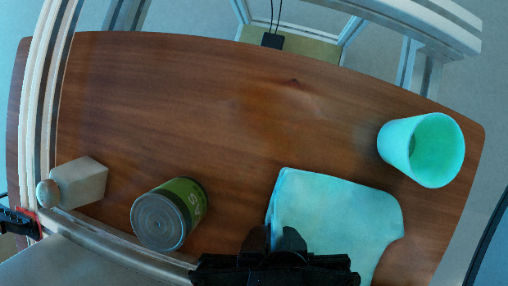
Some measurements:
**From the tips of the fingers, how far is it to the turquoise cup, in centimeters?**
14.3 cm, roughly.

